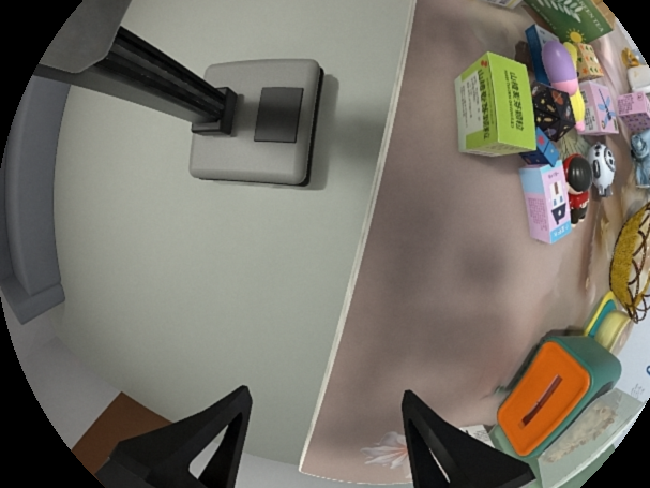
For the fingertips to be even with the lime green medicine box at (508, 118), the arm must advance 7.2 centimetres.
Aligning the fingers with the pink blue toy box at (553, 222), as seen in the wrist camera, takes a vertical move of 7.7 centimetres up.
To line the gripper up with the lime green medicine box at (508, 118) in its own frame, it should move 13.7 centimetres to the right and 16.2 centimetres up.
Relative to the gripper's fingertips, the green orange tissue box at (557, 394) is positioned 30.4 centimetres to the right, 14.9 centimetres down and 5.0 centimetres forward.
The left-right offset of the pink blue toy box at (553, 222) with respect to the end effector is 23.5 centimetres to the right.
